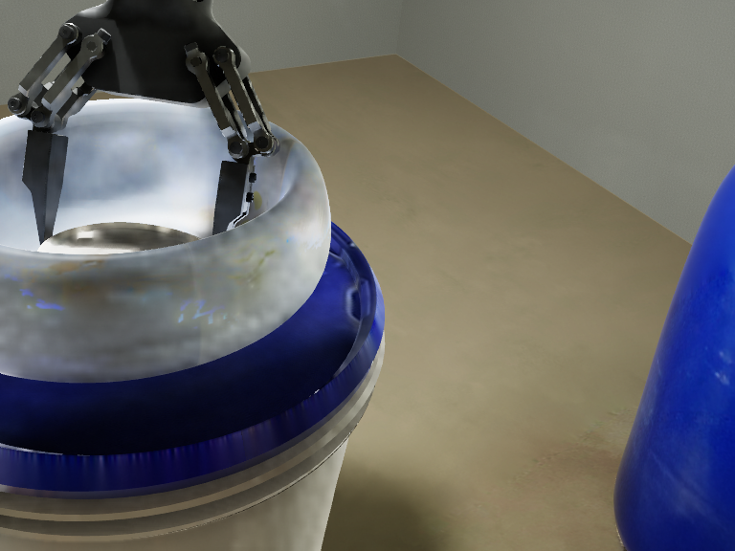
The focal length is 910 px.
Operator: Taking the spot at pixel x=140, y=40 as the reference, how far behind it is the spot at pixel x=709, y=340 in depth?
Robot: 106 cm
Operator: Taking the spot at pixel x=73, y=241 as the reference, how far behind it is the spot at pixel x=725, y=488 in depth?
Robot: 108 cm
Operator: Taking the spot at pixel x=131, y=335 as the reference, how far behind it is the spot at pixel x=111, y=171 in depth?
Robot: 13 cm
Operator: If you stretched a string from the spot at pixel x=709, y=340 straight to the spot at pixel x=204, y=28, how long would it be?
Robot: 126 cm
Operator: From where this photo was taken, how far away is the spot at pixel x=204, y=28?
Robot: 45 cm
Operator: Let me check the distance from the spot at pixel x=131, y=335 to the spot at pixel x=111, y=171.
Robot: 16 cm
